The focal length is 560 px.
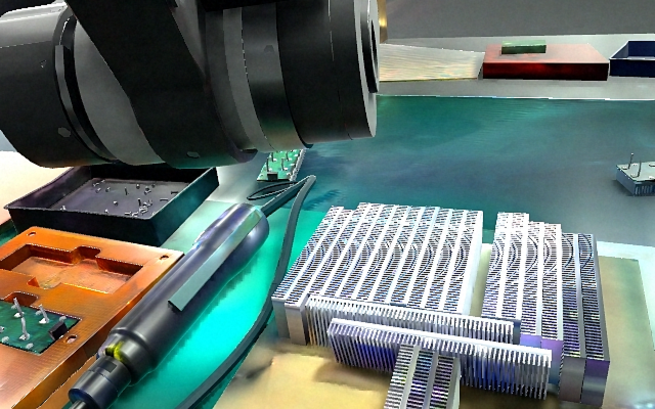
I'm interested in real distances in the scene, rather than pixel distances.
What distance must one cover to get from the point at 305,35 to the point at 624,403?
0.359 metres

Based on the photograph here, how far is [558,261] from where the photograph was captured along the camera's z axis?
48.5cm

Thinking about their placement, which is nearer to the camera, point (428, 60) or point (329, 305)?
point (329, 305)

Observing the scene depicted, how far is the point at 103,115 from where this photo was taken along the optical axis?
227mm

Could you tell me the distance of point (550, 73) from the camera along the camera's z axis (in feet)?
3.436

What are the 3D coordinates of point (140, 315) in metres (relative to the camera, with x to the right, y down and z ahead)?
(-0.157, 0.093, 0.474)

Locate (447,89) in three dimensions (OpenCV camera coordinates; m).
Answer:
(0.228, -0.218, 1.069)

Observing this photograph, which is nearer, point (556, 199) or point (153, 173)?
point (556, 199)

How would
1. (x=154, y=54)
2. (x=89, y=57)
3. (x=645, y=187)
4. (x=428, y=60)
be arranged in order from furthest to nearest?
1. (x=428, y=60)
2. (x=645, y=187)
3. (x=89, y=57)
4. (x=154, y=54)

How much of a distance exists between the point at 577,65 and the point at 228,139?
0.960 m

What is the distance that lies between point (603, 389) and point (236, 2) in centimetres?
35.7

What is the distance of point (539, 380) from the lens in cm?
41.4

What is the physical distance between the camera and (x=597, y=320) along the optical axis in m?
0.419

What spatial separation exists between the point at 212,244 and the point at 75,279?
0.160 m

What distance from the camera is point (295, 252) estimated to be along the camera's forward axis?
629 mm

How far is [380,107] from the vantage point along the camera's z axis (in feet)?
3.347

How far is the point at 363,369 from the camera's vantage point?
45.8 cm
